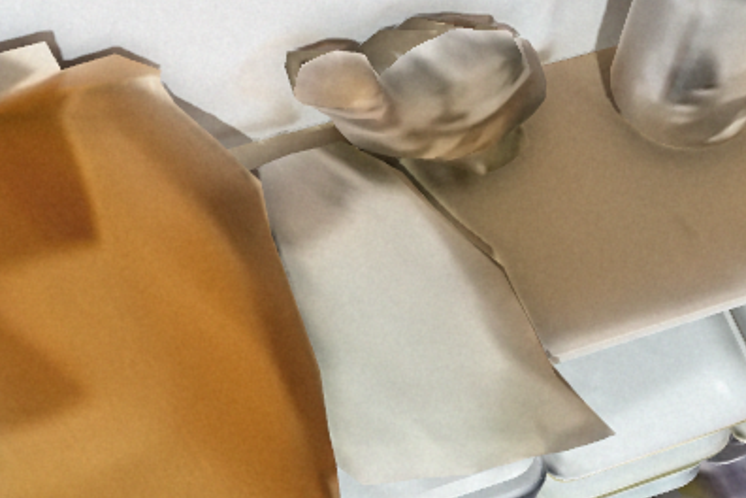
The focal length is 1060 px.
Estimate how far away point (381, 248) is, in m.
0.36
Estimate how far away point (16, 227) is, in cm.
33.0
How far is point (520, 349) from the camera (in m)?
0.35
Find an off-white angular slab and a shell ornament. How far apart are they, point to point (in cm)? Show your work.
Off-white angular slab: at (428, 406), depth: about 34.2 cm
Shell ornament: at (462, 82), depth: about 34.9 cm
Offset across the image: about 10.7 cm
Depth offset = 34.9 - 34.2 = 0.7 cm
Distance = sqrt(offset across the image^2 + depth offset^2) = sqrt(10.7^2 + 0.7^2) = 10.7 cm
